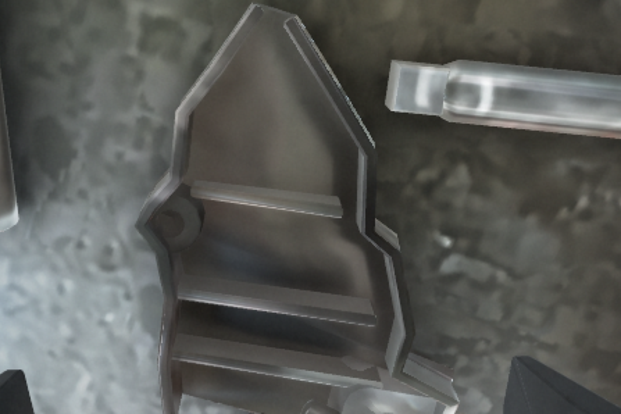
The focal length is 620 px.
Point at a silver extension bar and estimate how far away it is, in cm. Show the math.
Pixel: (568, 110)
Edges: (502, 126), (508, 64)
Apparent size = √((508 - 502)² + (126 - 64)²) = 62 px
Real size ≈ 1.6 cm
Distance from the camera = focal length · real size / apparent size = 620 · 1.6 / 62 = 16.0 cm
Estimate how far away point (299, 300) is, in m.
0.17
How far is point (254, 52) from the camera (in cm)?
16.4
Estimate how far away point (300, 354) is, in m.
0.18
